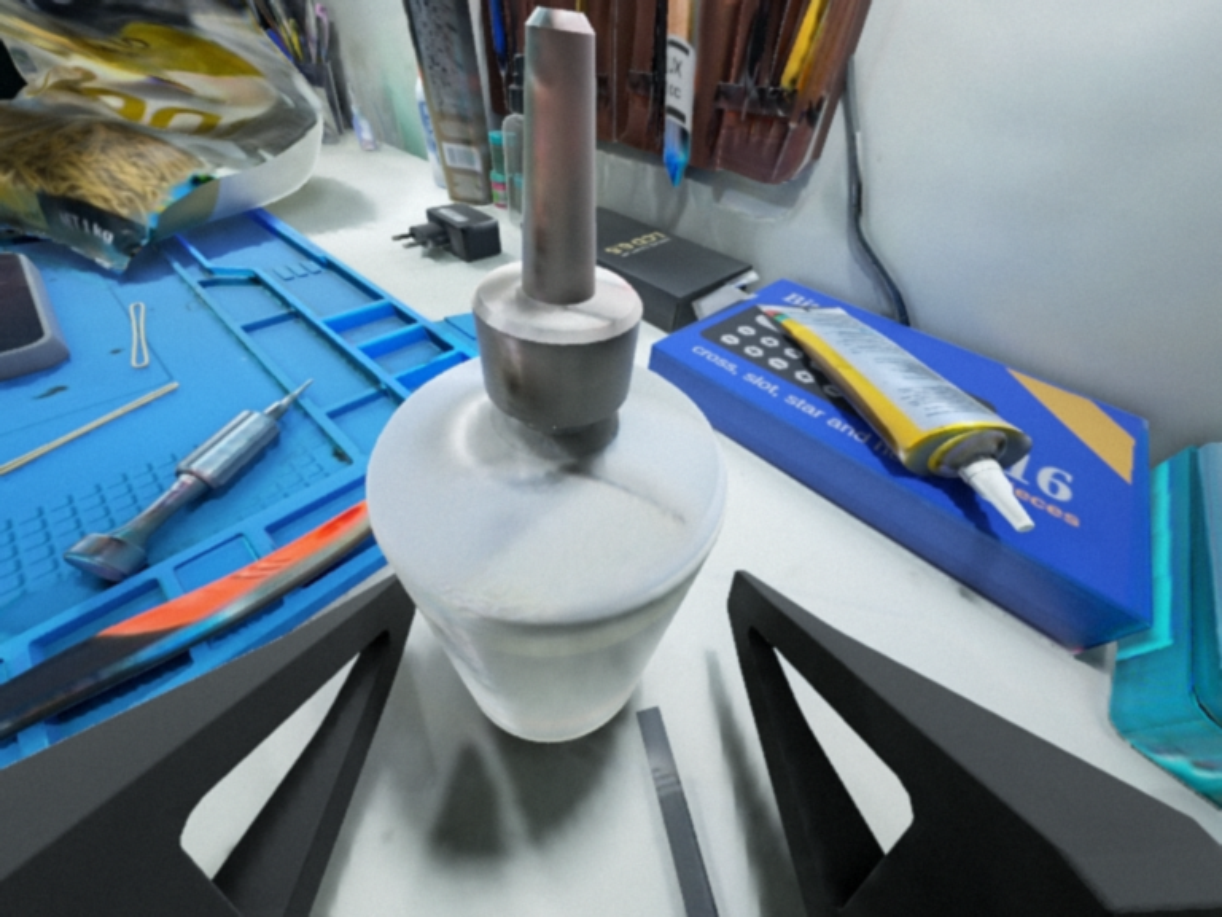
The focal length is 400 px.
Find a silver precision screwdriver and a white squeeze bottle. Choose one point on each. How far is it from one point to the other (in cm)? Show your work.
Silver precision screwdriver: at (206, 472), depth ≈ 15.0 cm
White squeeze bottle: at (471, 524), depth ≈ 4.9 cm
Gap in the image plane ≈ 13.6 cm
Depth gap = 15.0 - 4.9 = 10.1 cm
Total distance = √(gap in the image plane² + depth gap²) = √(13.6² + 10.1²) = 16.9 cm
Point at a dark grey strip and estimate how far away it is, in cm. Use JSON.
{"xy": [689, 877], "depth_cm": 9.6}
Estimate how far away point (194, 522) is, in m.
0.149
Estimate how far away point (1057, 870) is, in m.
0.038
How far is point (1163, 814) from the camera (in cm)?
4.2
